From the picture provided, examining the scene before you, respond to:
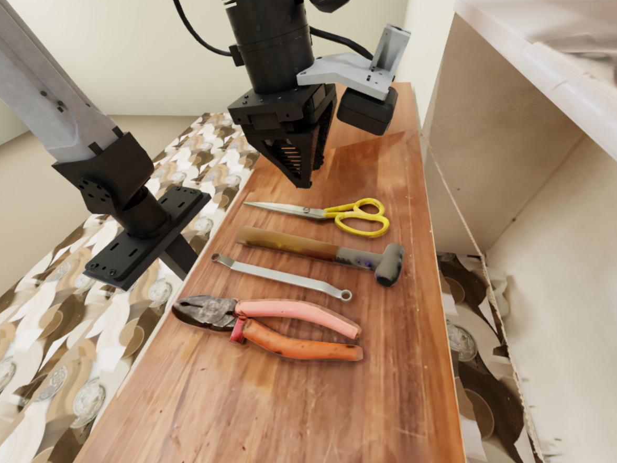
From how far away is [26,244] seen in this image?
113.3 cm

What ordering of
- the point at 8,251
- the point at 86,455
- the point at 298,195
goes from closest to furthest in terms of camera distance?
the point at 86,455, the point at 298,195, the point at 8,251

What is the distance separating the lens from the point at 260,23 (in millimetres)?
162

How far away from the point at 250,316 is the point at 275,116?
0.22m

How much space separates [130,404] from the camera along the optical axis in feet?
0.79

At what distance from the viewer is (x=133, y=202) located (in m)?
0.35

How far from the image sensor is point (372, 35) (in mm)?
1338

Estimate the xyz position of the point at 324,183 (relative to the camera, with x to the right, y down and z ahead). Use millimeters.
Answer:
(32, -92, 449)

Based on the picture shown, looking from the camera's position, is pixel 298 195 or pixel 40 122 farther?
pixel 298 195

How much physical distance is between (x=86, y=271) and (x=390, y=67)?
1.553 ft

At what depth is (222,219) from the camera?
409 millimetres

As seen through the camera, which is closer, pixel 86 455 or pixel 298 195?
pixel 86 455

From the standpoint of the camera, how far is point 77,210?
1.27 meters

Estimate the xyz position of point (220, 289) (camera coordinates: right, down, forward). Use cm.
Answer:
(-11.9, 7.9, 31.8)

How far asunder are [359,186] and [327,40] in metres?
1.42

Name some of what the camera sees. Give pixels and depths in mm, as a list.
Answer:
- silver wrench [290,279]: 304 mm
- hammer [384,272]: 273 mm
- orange handled pliers [212,315]: 280 mm
- yellow handled scissors [283,207]: 405 mm

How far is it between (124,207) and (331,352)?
33.4cm

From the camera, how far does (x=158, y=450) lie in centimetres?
21.3
